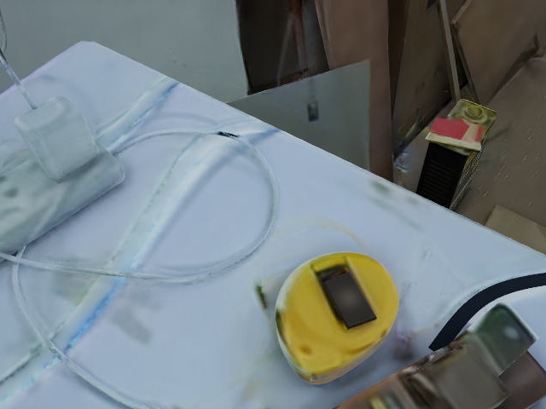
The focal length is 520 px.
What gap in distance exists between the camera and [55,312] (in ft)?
0.990

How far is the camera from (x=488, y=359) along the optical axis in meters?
0.233

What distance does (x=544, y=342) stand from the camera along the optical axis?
275mm

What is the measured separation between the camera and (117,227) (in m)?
0.337

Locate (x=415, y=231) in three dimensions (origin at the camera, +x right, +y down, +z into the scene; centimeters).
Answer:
(8.8, 1.7, 32.3)

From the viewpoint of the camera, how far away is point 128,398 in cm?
26.9

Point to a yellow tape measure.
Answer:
(338, 310)

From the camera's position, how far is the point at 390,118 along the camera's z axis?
1154 mm

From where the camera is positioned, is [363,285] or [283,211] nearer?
[363,285]

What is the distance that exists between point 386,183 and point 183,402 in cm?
18.5

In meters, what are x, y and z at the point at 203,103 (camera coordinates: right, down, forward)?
(-0.054, -0.078, 0.407)

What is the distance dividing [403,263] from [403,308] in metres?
0.029

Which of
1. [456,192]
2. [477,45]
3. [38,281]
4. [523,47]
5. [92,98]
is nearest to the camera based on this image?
[38,281]

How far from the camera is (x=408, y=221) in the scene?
32.8 cm

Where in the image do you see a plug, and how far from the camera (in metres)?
[73,141], 0.325 metres

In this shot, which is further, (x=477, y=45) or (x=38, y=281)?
(x=477, y=45)

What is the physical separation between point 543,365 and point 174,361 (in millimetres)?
191

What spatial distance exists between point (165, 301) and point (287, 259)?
0.075 meters

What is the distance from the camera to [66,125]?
1.034ft

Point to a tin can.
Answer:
(455,167)
